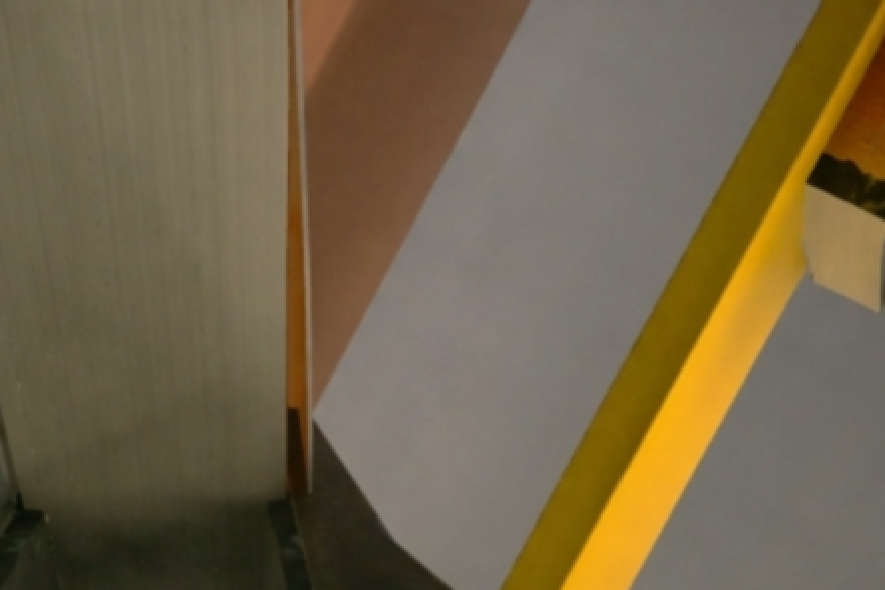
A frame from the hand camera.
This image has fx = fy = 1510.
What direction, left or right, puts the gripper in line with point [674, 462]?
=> right
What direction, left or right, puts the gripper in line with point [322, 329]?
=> right
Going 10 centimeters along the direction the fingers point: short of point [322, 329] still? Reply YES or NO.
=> YES
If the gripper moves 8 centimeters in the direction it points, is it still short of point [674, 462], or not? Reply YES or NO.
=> YES
